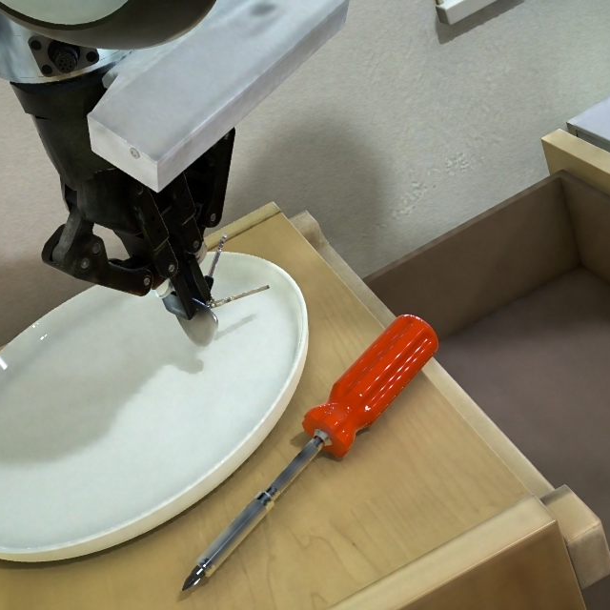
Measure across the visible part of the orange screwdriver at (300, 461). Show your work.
Physical span ≈ 18.4 cm
Endpoints: (187, 588), (425, 322)
Apparent span = √((425 − 187)² + (588 − 322)²) = 357 px
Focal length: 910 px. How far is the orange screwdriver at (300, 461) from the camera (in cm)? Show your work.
Depth = focal length × physical span ÷ apparent span = 910 × 18.4 ÷ 357 = 46.9 cm
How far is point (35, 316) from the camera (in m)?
0.821
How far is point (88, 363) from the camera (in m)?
0.632
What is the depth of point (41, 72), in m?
0.385
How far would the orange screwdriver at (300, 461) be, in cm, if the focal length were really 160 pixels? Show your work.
Depth = focal length × physical span ÷ apparent span = 160 × 18.4 ÷ 357 = 8.2 cm
